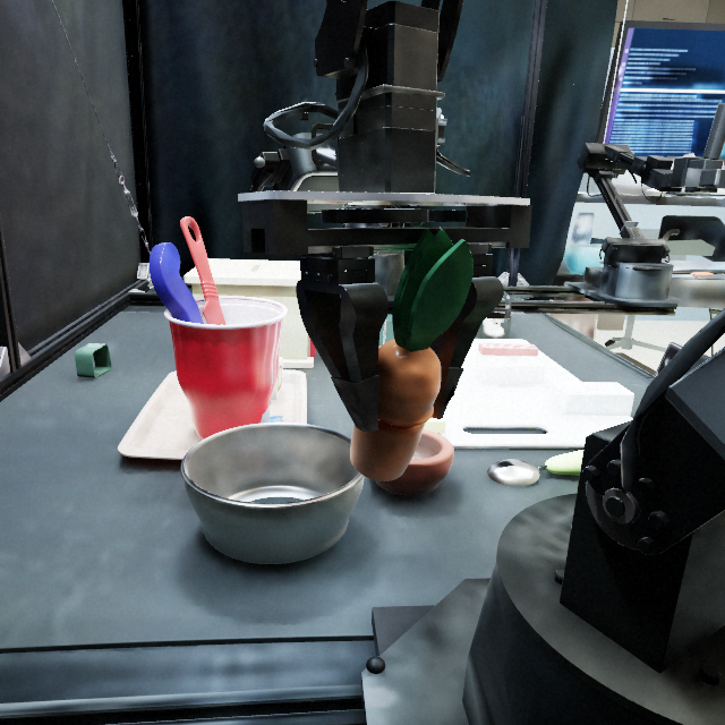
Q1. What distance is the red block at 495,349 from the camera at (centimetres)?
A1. 78.4cm.

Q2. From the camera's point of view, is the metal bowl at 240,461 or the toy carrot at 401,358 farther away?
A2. The metal bowl.

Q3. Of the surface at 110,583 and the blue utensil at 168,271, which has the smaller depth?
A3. The surface at 110,583.

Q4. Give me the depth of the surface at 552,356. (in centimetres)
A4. 82.0cm.

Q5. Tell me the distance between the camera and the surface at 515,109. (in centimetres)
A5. 118.9cm.

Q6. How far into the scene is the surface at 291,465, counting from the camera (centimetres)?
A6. 44.1cm.

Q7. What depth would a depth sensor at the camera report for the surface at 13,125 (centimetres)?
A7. 66.0cm.

